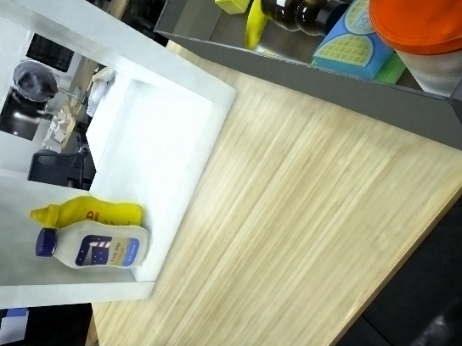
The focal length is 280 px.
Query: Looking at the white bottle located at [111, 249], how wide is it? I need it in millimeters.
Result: I'd estimate 69 millimeters.
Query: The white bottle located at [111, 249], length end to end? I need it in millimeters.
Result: It's about 148 millimeters long.
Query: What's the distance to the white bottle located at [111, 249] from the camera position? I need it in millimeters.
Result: Maybe 446 millimeters.
